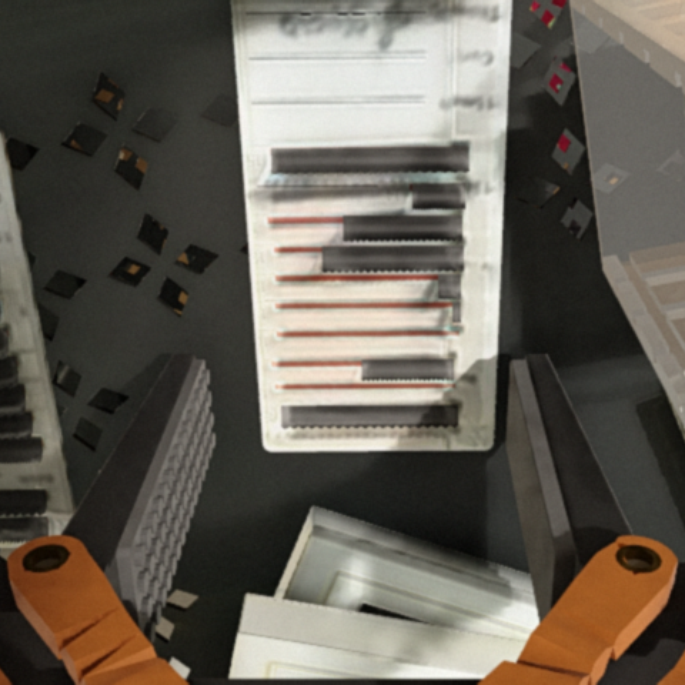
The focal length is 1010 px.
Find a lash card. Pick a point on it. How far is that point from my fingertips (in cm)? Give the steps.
Where the fingertips would meet: pixel (361, 388), depth ≈ 21.0 cm
Lash card: pixel (326, 199), depth ≈ 20.0 cm
Forward = object depth - fingertip depth = 20.0 - 21.0 = -1.0 cm
Right of the fingertips ≈ -0.7 cm
Down from the fingertips ≈ -3.8 cm
Distance = sqrt(forward^2 + right^2 + down^2) = sqrt((-1.0)^2 + (-0.7)^2 + (-3.8)^2) = 4.0 cm
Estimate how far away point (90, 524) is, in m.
0.15
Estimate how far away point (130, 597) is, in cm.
14.7
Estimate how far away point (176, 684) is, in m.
0.11
